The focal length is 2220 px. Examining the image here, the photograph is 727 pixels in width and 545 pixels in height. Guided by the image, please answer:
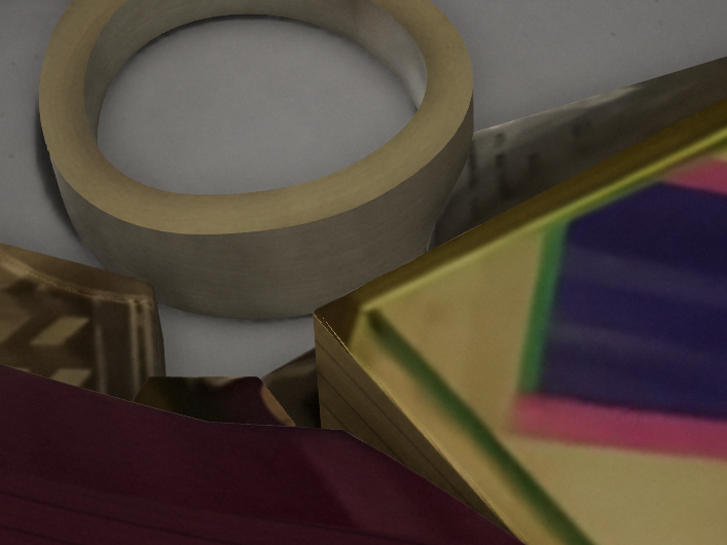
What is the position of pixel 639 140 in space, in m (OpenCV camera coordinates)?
(0.059, -0.029, 0.478)

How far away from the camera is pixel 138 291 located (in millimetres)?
455

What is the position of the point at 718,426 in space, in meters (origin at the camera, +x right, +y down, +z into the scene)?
(0.062, 0.027, 0.386)

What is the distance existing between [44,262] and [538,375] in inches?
4.76

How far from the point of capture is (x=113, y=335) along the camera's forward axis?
0.45 m

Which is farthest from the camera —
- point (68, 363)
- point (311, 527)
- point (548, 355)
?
point (68, 363)

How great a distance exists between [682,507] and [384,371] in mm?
58

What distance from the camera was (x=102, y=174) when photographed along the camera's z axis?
47.2 centimetres

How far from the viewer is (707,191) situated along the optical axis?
1.360 ft

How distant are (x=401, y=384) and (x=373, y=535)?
61mm

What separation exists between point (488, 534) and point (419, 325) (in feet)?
0.20

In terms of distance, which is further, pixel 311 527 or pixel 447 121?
pixel 447 121

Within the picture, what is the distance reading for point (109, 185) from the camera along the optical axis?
1.540ft

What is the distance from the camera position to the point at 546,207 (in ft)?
1.36

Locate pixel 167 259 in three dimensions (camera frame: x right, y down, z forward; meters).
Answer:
(-0.041, -0.003, 0.464)

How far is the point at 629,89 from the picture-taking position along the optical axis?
0.49 metres

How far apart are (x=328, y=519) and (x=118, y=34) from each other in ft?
0.67

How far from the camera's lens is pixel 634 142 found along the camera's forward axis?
0.48 meters

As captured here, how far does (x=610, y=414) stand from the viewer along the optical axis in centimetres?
38.8

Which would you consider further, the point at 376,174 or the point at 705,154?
the point at 376,174

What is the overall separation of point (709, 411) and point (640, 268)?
0.03 metres

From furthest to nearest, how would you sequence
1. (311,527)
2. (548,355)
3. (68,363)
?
(68,363), (548,355), (311,527)
